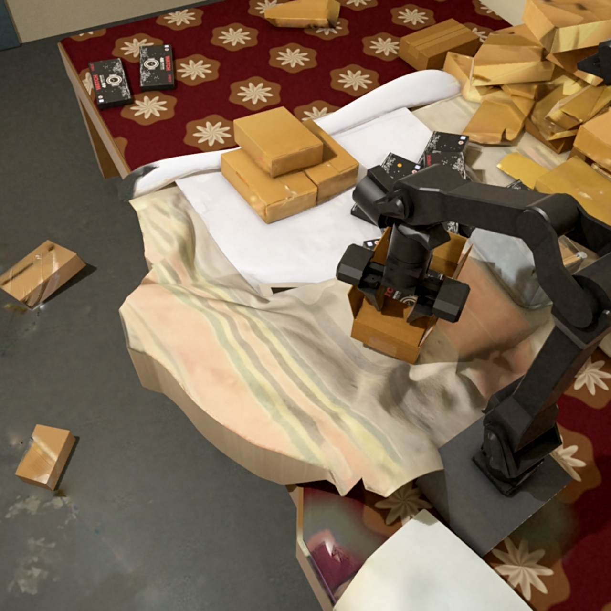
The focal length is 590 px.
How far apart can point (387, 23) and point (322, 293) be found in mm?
1068

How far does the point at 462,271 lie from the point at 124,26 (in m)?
1.235

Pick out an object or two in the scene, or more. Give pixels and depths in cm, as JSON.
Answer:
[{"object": "sealed carton", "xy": [339, 172], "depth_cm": 125.3}, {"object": "cardboard box", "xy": [494, 126], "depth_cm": 140.7}]

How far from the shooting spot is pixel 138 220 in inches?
74.65

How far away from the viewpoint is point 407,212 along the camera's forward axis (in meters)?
0.700

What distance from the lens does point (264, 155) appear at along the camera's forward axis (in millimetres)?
1208

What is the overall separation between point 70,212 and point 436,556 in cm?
156.3

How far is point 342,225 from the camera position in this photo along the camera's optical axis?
1.247 metres

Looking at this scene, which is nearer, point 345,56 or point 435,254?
point 435,254

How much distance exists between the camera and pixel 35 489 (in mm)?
1388

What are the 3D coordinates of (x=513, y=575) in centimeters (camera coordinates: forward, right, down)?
(86.6, 30.3, 39.3)

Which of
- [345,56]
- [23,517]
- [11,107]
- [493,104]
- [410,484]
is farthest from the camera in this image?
[11,107]

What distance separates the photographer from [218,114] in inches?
57.65

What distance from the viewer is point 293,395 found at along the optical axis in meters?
0.912

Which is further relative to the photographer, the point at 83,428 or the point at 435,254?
the point at 83,428

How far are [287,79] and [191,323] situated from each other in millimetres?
864

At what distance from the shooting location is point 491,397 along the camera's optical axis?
727 mm

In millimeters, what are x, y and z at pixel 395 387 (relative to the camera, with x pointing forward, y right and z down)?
(932, 142, 128)
